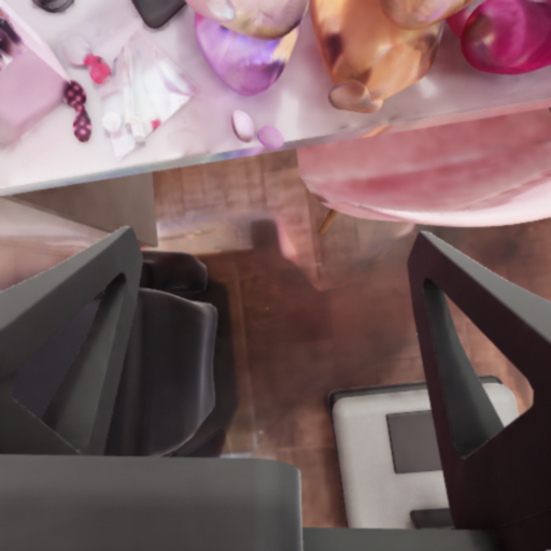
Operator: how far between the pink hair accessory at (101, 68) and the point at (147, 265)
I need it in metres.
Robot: 0.461 m
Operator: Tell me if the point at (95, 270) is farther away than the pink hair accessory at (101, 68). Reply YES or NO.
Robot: NO
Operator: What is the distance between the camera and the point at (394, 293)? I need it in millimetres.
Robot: 1161 mm
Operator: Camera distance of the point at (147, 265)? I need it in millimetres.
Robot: 861 mm
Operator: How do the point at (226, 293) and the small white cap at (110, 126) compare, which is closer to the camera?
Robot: the small white cap at (110, 126)
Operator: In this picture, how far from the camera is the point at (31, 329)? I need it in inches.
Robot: 2.7 in
